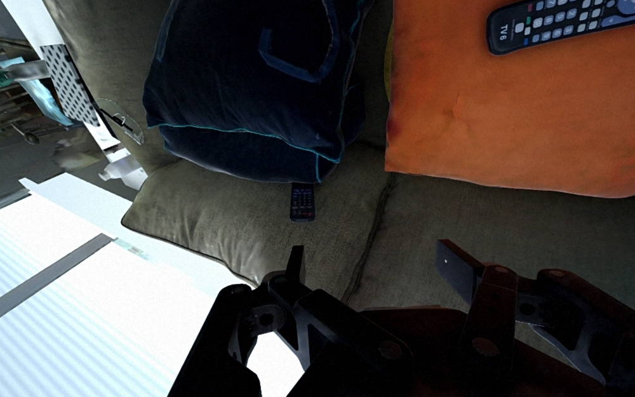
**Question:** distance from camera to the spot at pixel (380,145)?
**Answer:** 0.650 m

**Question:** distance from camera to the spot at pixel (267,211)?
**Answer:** 0.540 m

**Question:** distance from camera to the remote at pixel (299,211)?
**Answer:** 0.454 m

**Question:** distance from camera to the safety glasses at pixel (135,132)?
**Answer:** 0.656 m

